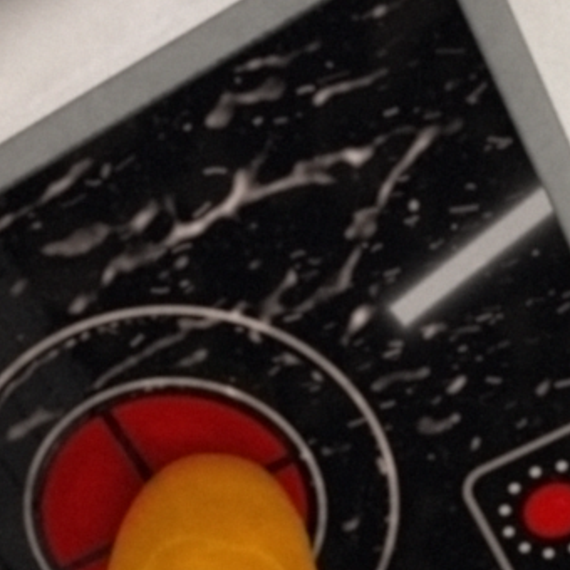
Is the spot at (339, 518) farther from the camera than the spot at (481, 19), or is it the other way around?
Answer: It would be the spot at (339, 518).
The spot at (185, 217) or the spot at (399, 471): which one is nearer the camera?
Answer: It's the spot at (185, 217).
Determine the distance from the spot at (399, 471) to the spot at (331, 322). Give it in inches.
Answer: 1.5 inches or so.
